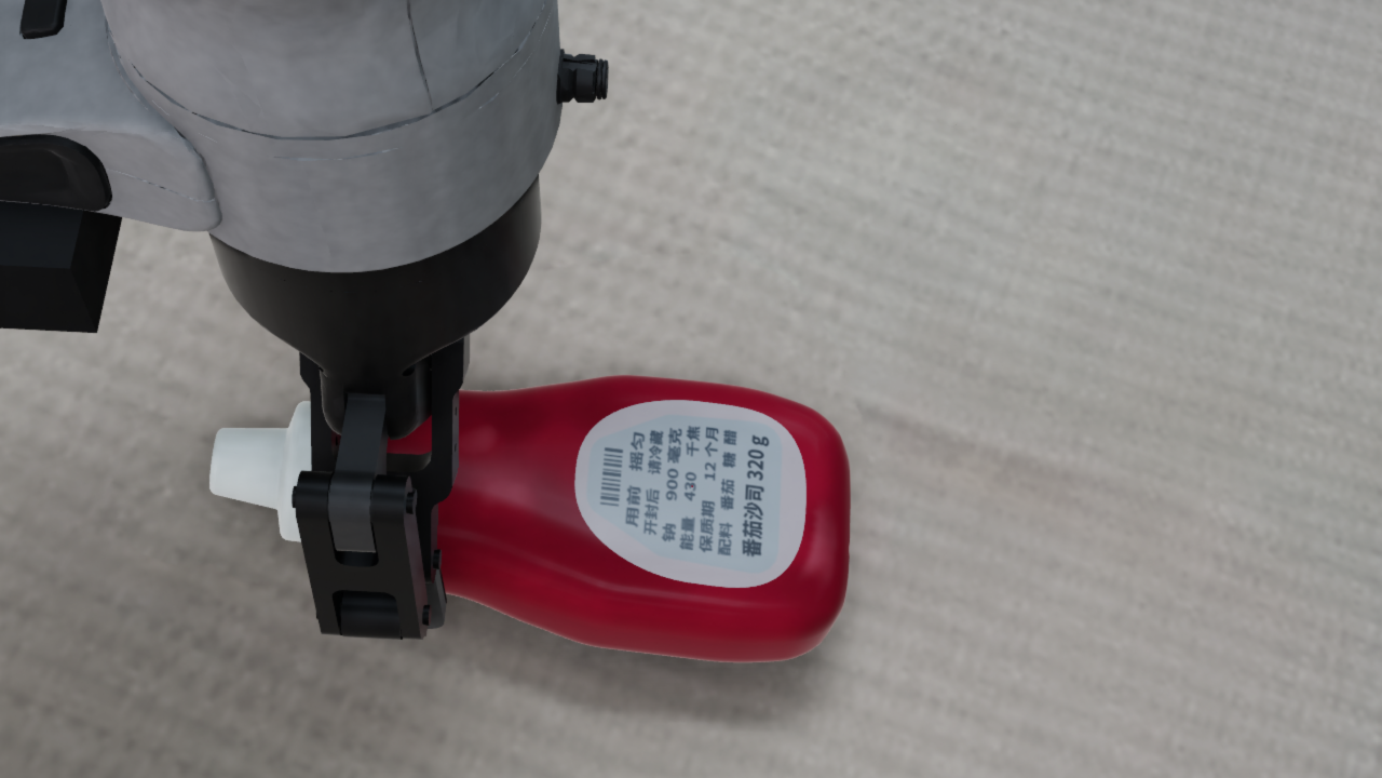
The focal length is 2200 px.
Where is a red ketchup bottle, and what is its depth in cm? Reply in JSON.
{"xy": [747, 471], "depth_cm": 61.3}
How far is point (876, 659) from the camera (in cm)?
64.1
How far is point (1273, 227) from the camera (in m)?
0.747
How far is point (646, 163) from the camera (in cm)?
71.4
